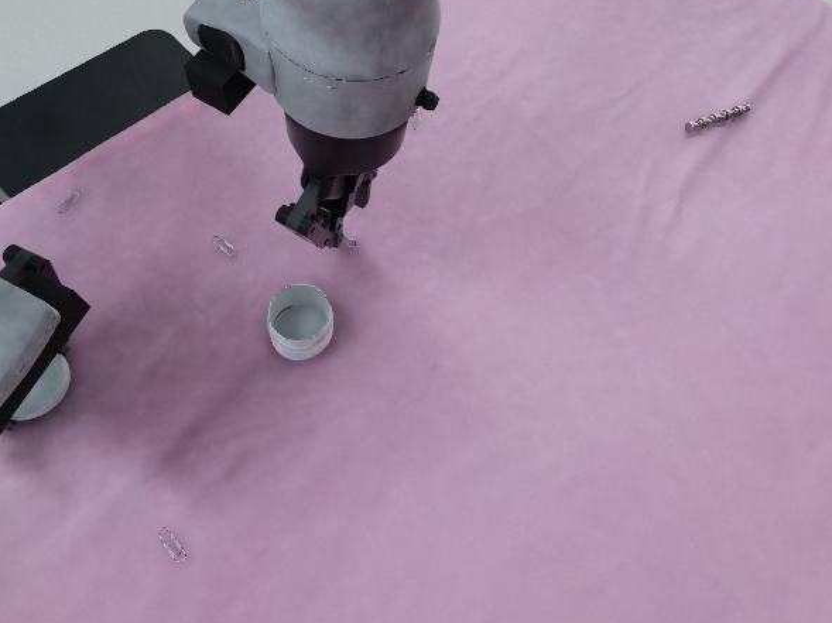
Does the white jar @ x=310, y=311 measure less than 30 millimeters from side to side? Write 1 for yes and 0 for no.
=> 0
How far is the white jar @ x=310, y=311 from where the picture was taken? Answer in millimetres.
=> 485
